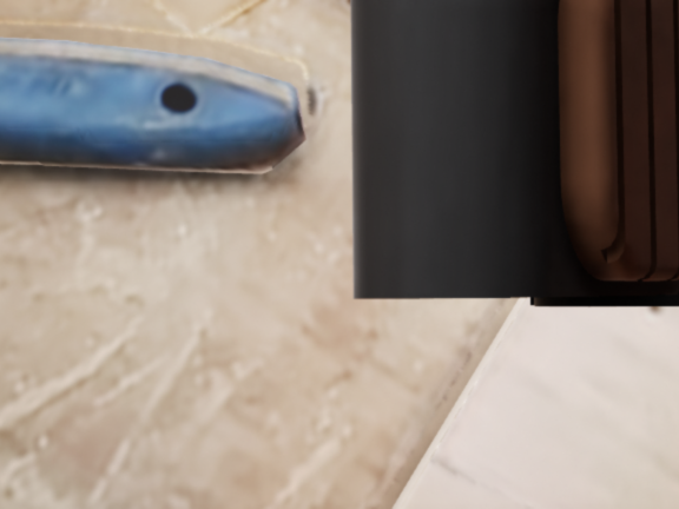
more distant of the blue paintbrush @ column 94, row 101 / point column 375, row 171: The blue paintbrush @ column 94, row 101.
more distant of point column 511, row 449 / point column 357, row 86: Point column 511, row 449.
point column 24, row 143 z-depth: 19.7 cm.
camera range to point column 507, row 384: 18.1 cm.
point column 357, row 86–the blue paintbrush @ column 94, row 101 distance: 16.1 cm.
